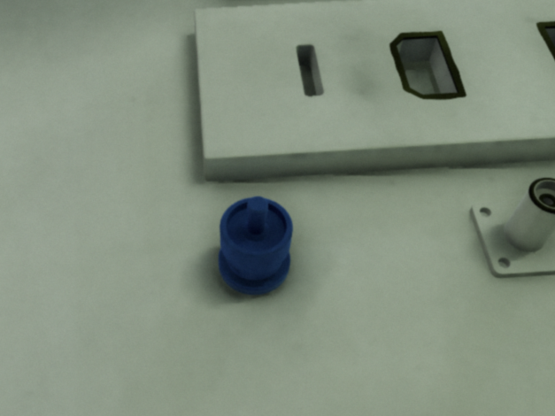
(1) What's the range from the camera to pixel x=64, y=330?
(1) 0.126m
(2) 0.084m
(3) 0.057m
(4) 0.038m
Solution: 1
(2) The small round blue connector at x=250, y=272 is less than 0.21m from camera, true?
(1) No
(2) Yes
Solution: 2
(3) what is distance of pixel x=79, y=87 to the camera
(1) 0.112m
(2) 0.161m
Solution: 2
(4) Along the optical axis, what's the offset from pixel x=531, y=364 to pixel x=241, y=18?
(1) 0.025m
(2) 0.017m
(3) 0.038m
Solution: 3
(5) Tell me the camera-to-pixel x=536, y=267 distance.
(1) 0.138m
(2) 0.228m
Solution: 1
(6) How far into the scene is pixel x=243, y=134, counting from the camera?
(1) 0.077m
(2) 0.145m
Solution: 2
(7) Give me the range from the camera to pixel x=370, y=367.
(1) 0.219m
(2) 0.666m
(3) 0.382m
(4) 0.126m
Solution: 4
